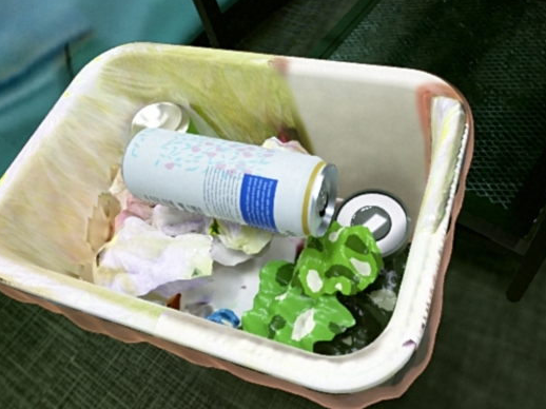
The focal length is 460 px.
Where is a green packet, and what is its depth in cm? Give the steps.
Position in the image: (316, 266)
Edges: (304, 247), (375, 278)
Size in pixels = √((375 − 304)² + (278 − 247)²) = 77 px
Physical size ≈ 5.8 cm
Distance from the camera = focal length × physical size ÷ size in pixels = 460 × 5.8 ÷ 77 = 34.6 cm
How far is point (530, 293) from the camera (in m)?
0.608
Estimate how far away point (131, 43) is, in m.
0.406
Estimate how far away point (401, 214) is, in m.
0.394
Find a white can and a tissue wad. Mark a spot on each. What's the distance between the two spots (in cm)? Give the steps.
White can: at (208, 182), depth ≈ 30.9 cm
Tissue wad: at (149, 250), depth ≈ 33.2 cm
Difference in the image plane ≈ 6.8 cm
Depth difference = 33.2 − 30.9 = 2.3 cm
Straight-line distance = √(difference in the image plane² + depth difference²) = √(6.8² + 2.3²) = 7.2 cm
